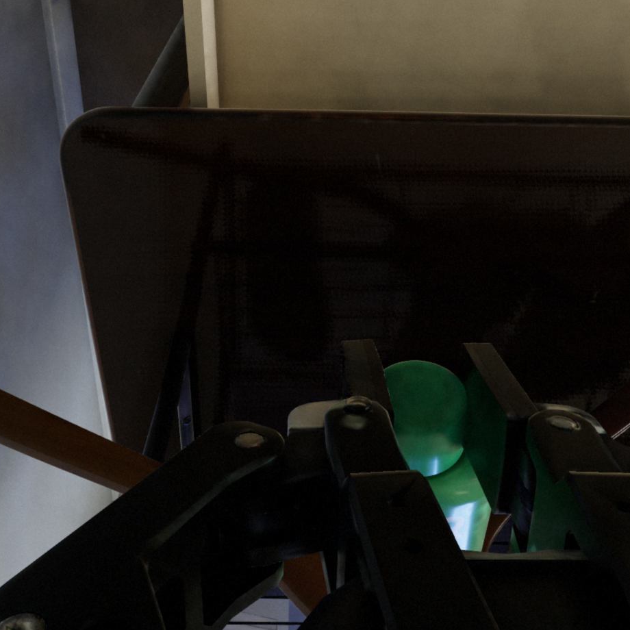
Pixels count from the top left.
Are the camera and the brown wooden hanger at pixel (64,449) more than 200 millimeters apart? yes
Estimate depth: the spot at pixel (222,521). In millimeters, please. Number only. 125
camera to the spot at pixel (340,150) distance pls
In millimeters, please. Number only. 448
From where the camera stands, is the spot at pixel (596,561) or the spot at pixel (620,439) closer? spot at pixel (596,561)
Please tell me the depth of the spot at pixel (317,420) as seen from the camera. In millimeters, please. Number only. 136
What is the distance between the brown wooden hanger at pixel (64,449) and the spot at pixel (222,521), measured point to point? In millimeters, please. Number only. 242
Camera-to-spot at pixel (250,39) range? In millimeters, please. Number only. 524
